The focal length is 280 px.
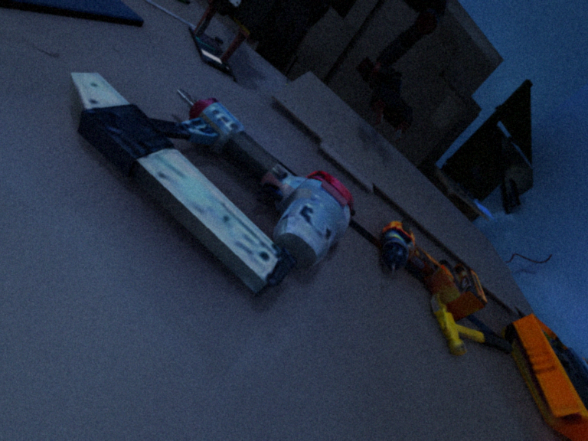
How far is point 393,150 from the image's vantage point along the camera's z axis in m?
1.13

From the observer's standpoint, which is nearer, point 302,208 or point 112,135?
point 112,135

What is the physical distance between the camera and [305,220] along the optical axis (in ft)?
1.15

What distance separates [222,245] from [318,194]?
158 millimetres

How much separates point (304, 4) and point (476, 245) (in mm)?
1139

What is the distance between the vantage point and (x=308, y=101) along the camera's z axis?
833mm

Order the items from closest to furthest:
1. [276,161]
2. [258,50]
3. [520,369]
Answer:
1. [276,161]
2. [520,369]
3. [258,50]

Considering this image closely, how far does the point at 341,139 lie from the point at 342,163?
0.431ft

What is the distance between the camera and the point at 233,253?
0.949 feet

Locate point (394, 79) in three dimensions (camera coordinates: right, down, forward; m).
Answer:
(0.343, -0.478, 0.929)

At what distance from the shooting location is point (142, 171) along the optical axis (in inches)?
11.55

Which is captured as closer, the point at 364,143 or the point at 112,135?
the point at 112,135

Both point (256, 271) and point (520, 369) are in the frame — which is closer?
point (256, 271)

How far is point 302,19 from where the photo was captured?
1105 mm

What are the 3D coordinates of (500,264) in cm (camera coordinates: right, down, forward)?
(85.9, 18.3, 110.9)

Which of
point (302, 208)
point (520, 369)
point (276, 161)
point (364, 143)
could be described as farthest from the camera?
point (364, 143)

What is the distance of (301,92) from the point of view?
844mm

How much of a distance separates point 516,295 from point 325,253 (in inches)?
39.80

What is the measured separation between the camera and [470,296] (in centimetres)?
53.2

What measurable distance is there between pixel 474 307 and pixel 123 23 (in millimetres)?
851

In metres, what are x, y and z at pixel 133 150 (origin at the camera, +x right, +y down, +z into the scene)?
(-0.158, -0.069, 0.291)

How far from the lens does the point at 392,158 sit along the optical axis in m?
1.02

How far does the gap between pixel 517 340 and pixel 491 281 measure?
10.86 inches
